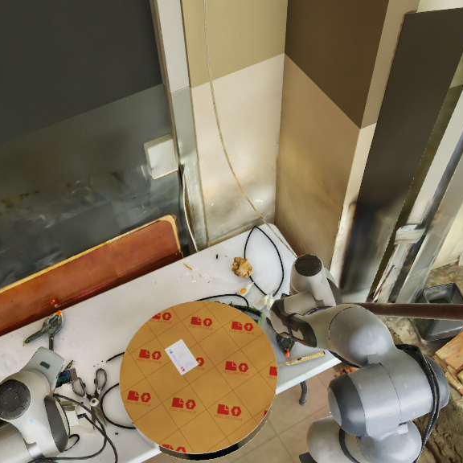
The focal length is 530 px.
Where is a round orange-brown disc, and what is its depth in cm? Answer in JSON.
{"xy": [172, 370], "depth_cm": 162.1}
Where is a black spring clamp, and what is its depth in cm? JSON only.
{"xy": [57, 327], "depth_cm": 179.0}
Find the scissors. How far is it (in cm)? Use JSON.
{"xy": [94, 400], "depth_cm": 164.2}
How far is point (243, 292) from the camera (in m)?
1.85
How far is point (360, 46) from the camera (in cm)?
119.6
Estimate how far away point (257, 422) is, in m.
1.51
